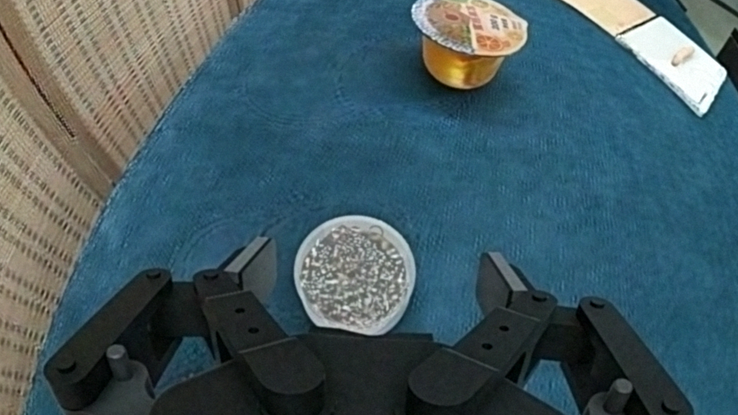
What is the depth gap between the gripper fingertips and the orange jelly cup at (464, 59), along the approach direction only (cm)? Round it.
Answer: 12 centimetres or so.
What is the depth gap between the gripper fingertips and the spot at (466, 33), along the approach direction only (cm)? Round it.
Answer: 12 centimetres or so.
What is the depth gap between the gripper fingertips and the spot at (476, 27), along the approach direction only (cm)? Round it.
Answer: 12 centimetres or so.
What is the depth gap between the gripper fingertips and the spot at (681, 98), along the approach direction only (cm)? Round it.
Answer: 20 centimetres or so.
Tell me whether the orange jelly cup sits left of the fingers. (Y/N)
Answer: N
what's the side-to-side gap from the fingers to the spot at (466, 33)
(in cm) Round it.
Answer: Should be 6 centimetres to the right.
